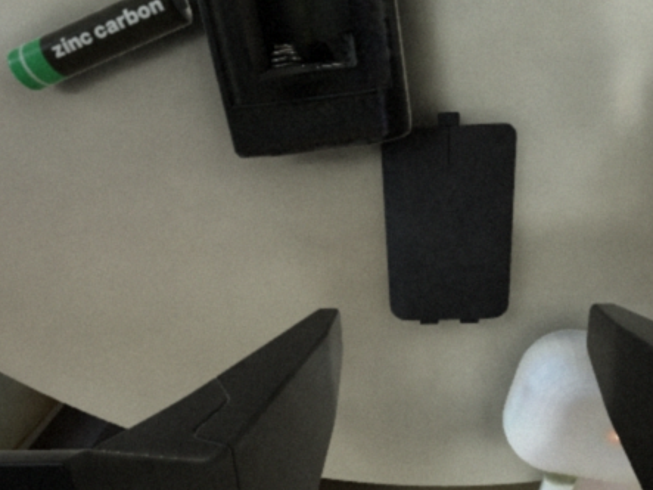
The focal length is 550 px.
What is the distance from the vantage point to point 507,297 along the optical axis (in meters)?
0.154

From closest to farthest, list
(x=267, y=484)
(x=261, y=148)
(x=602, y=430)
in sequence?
(x=267, y=484) → (x=261, y=148) → (x=602, y=430)

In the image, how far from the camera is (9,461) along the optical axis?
39 mm

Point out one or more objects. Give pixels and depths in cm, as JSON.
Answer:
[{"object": "charging cable", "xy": [550, 486], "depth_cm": 17.8}, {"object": "matte black battery cover", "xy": [428, 233], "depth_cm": 14.7}, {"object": "matte black remote", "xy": [291, 53], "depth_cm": 12.5}]

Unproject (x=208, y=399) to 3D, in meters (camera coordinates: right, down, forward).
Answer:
(-0.014, 0.019, 0.072)

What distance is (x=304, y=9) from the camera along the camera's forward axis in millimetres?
123

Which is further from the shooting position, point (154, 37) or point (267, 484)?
point (154, 37)

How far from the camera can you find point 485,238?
0.477 ft

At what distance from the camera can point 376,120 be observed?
0.118 m

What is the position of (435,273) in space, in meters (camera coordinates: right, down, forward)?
(0.032, 0.008, 0.152)

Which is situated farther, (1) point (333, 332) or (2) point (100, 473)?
(1) point (333, 332)

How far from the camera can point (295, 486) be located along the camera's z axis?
0.264 feet

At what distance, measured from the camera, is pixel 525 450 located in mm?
154

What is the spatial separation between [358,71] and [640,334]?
0.244ft

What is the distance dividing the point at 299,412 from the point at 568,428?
0.332 ft

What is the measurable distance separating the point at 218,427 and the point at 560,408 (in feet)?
0.372

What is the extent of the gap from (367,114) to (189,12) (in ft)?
0.166

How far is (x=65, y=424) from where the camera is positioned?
444 mm
